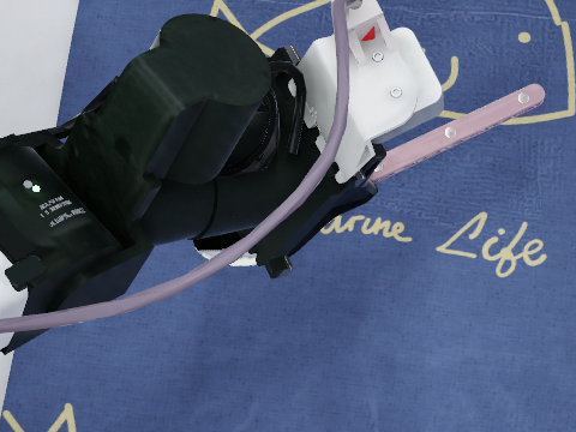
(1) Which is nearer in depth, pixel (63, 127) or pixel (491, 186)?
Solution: pixel (63, 127)
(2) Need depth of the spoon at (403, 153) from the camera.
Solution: 1.36 m
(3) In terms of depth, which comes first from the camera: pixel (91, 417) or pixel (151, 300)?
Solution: pixel (151, 300)
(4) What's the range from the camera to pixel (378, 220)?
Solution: 1.43 m
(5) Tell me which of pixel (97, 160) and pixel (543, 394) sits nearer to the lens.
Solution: pixel (97, 160)
